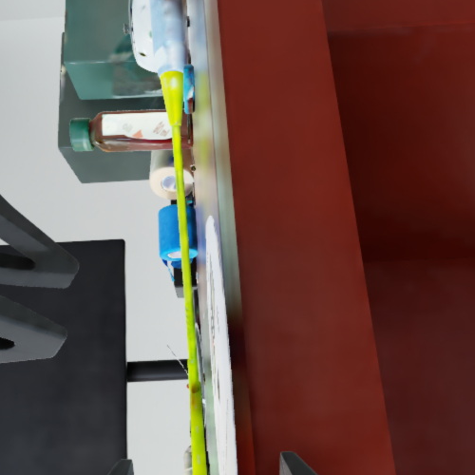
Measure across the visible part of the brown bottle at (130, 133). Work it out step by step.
True span ≈ 4.3 cm
Endpoints: (129, 110), (131, 150)
Span in the image = sqrt((131 - 129)^2 + (150 - 110)^2) = 40 px
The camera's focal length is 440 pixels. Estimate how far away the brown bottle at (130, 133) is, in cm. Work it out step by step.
Depth = focal length * true span / span in the image = 440 * 4.3 / 40 = 47.3 cm
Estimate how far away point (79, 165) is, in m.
0.682
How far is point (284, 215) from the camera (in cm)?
14.7
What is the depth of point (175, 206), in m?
0.548
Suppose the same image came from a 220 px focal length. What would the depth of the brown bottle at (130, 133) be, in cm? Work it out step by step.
Depth = focal length * true span / span in the image = 220 * 4.3 / 40 = 23.6 cm
